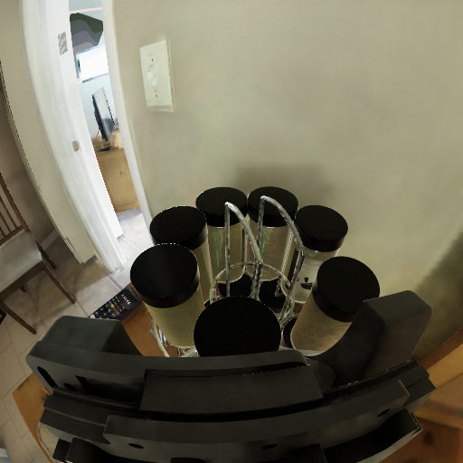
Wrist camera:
how far left or right do the fingers have to go to be in line with the seasoning rack at (254,290)
Give it in inches.
=> Right: 0.5 inches
How far off are the gripper fingertips from the surface at (269,112)? Give it in inches.
=> 9.4 inches
What three-part shift, in the hand's frame, reaches the surface at (362,236)? Give it in inches.
=> Right: 6.5 inches, then up: 1.5 inches, then forward: 4.5 inches
Relative to the hand, does the surface at (254,62) fall on the left or right?
=> Right
How far must I push the gripper forward so the fingertips line up with the surface at (254,62)? Give it in inches.
=> 5.6 inches
